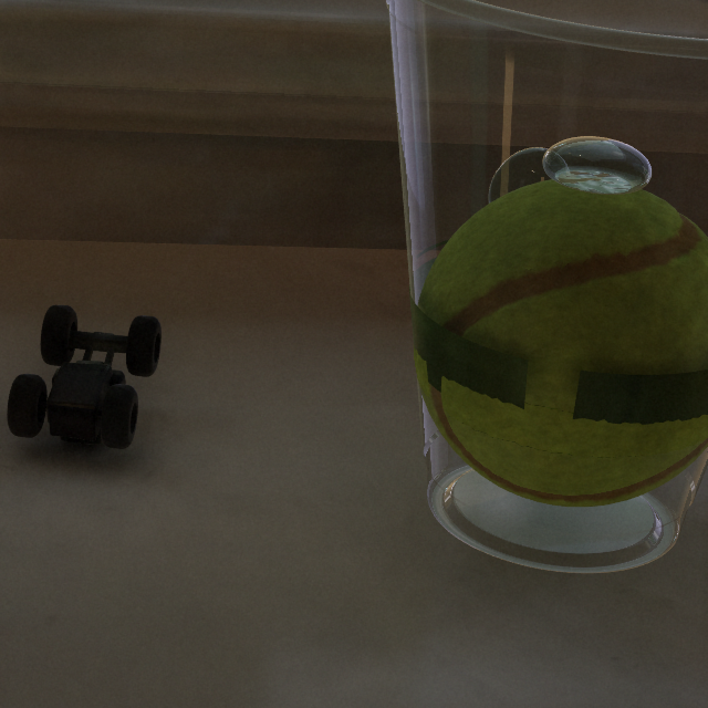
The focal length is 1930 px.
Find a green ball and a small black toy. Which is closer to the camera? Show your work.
Green ball: at (652, 439), depth: about 35.5 cm
Small black toy: at (95, 398), depth: about 39.3 cm
Compare the depths: 35.5 < 39.3
Closer to the camera: green ball
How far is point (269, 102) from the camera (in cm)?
48.0
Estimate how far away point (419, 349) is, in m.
0.371
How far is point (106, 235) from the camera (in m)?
0.522
